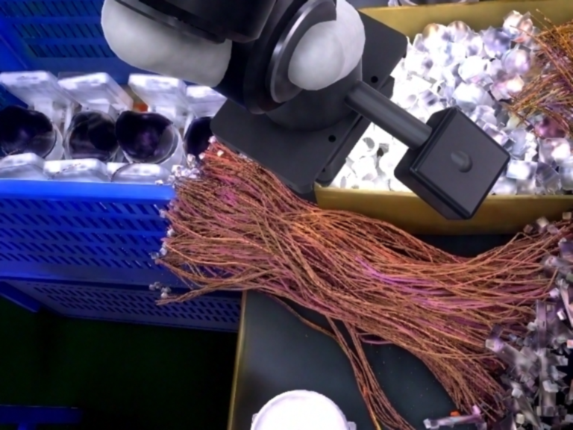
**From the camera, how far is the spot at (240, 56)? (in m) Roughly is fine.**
~0.21 m

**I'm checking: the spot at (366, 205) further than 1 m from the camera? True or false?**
false

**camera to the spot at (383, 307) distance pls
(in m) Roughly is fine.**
~0.58 m

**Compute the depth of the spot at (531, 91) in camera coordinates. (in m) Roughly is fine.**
~0.57 m

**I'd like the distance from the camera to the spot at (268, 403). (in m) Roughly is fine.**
~0.57 m

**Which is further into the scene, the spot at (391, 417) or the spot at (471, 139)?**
the spot at (391, 417)

